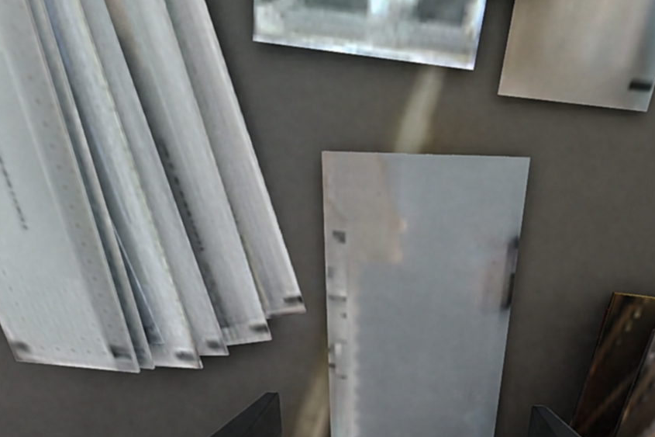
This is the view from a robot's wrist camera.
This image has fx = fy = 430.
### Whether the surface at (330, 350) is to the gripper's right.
No

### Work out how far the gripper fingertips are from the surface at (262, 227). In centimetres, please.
From the fingertips, the distance to the surface at (262, 227) comes to 5.8 cm.

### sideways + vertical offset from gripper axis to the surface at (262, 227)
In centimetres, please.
To line the gripper up with the surface at (262, 227) in its own frame, it should move 3.6 cm to the left and 4.2 cm up.

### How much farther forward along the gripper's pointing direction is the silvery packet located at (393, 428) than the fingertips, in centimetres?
The forward distance from the fingertips along the tool axis to the silvery packet located at (393, 428) is 1.6 cm.

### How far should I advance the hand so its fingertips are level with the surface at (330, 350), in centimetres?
The gripper's remaining advance to be level with the surface at (330, 350) is 1.7 cm.

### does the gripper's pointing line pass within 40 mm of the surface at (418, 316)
Yes

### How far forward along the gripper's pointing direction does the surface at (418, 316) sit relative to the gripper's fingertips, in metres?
In the gripper's forward direction, the gap from the tips to the surface at (418, 316) measures 0.016 m.

